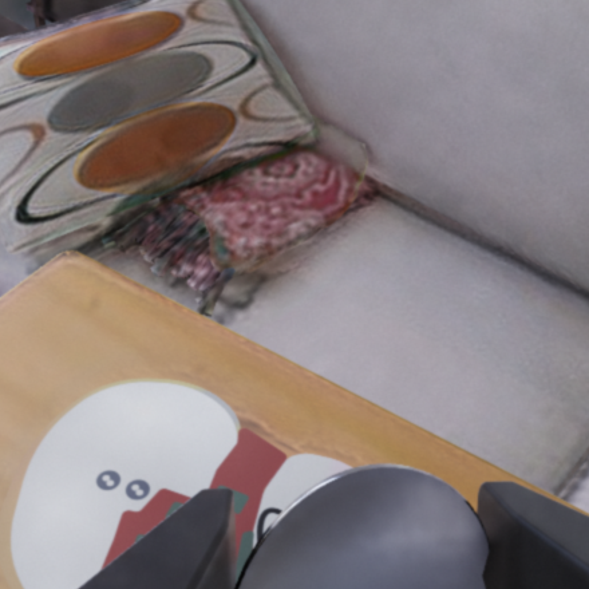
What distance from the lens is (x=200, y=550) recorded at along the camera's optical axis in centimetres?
8.1

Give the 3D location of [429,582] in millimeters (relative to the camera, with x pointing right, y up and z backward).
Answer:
(18, -38, -108)

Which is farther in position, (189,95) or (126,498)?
(189,95)

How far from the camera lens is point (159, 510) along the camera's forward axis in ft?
0.84

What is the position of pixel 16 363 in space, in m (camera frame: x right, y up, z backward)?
(-0.101, -0.025, -0.298)

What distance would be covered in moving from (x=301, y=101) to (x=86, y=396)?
1.04m

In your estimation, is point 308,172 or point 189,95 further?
point 308,172

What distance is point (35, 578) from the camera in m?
0.24

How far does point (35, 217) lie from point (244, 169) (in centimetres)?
31.6

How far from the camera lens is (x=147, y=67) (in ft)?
3.73

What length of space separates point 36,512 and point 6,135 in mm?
899

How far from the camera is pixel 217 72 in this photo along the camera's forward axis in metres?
1.18

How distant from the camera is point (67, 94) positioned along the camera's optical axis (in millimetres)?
1087

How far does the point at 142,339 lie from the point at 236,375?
39mm

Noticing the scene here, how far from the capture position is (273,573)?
0.321ft

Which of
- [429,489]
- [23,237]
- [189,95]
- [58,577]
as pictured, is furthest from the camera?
[189,95]

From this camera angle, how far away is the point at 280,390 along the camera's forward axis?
0.29 metres
